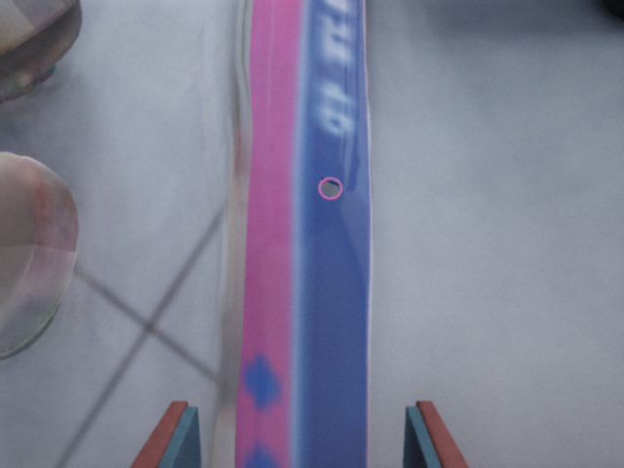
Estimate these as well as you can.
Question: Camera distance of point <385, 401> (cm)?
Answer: 16.8 cm

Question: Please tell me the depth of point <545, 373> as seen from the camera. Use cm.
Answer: 15.8 cm

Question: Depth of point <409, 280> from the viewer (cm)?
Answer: 16.7 cm

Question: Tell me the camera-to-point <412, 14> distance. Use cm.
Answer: 16.6 cm

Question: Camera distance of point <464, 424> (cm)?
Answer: 16.3 cm

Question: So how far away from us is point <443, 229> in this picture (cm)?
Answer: 16.4 cm

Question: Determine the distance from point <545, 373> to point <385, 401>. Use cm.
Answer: 6.1 cm

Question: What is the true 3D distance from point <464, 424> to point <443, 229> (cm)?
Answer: 7.6 cm

